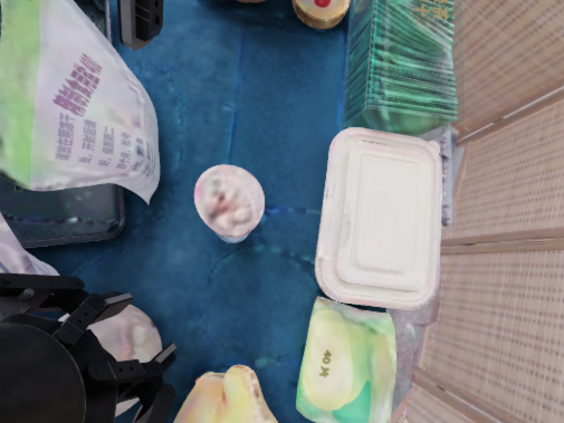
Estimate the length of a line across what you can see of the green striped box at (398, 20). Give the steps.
Real size: about 13.1 cm
Opposite edges: (349, 16), (463, 27)
Apparent size = sqrt((463 - 349)^2 + (27 - 16)^2) = 115 px
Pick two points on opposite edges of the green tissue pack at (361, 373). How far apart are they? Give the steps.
Real size: about 10.4 cm
Opposite edges: (301, 363), (395, 379)
Apparent size = sqrt((395 - 301)^2 + (379 - 363)^2) = 95 px
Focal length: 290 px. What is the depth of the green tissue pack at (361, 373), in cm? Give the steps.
Distance from the camera = focal length * real size / apparent size = 290 * 10.4 / 95 = 31.7 cm
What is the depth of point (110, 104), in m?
0.239
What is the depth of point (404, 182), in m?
0.304
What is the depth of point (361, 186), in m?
0.297
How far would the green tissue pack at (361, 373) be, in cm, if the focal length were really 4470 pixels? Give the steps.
Distance from the camera = focal length * real size / apparent size = 4470 * 10.4 / 95 = 489.3 cm
